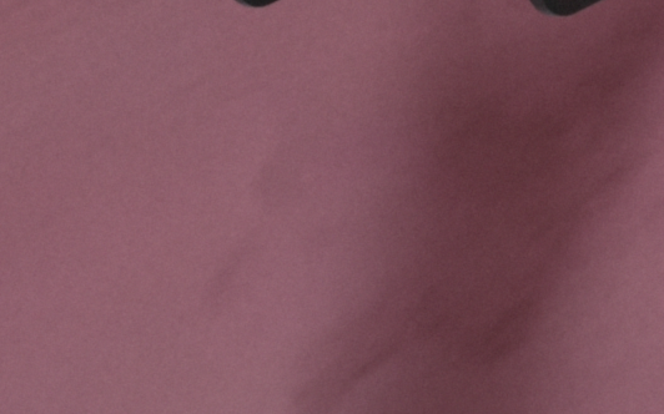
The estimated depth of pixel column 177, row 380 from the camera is 81.1 cm.
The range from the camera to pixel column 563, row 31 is 78.8 cm.
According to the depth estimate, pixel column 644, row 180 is 74.4 cm from the camera.
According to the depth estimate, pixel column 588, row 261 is 74.3 cm from the camera.
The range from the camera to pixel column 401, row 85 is 81.5 cm.
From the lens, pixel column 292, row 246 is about 81.1 cm away.
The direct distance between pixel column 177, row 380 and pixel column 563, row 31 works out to 11.6 cm.
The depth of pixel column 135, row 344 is 82.8 cm.
